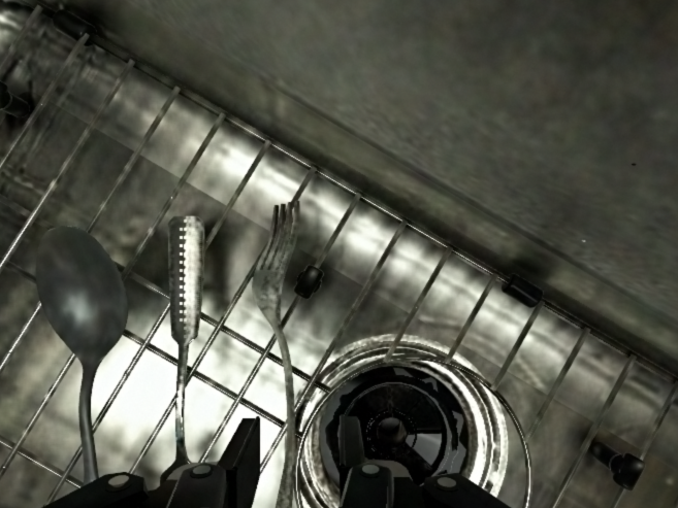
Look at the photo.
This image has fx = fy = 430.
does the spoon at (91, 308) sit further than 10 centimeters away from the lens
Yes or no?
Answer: Yes
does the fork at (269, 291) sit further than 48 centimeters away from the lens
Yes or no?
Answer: No
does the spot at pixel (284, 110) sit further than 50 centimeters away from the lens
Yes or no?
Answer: No
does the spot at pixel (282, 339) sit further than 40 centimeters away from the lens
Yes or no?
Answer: No
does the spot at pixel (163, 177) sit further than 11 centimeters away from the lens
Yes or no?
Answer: Yes
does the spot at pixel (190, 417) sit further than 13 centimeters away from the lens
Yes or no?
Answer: Yes
